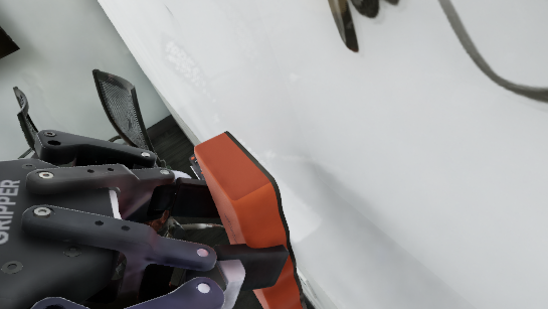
Prompt: As seen in the photo, which lies farther from the camera: the orange eraser near <247, 203> or the chair near <112, 88>?
Response: the chair

Prompt: For the log: distance between the orange eraser near <247, 203> and the chair near <112, 88> (meters)?
Response: around 1.403 m

Prompt: Of the spot at pixel <160, 238> and the spot at pixel <127, 83>, which one is farther from the camera?
Response: the spot at pixel <127, 83>

Prompt: I'd like to know which is nearer the camera: the spot at pixel <179, 228> or the spot at pixel <254, 223>.
Response: the spot at pixel <254, 223>

Prompt: Determine whether the spot at pixel <107, 300> is located at a distance greater than 0.092 m from the camera. Write 1 for yes and 0 for no.
Response: 1

Prompt: closer to camera: the spot at pixel <66, 142> or the spot at pixel <202, 265>?
Response: the spot at pixel <202, 265>

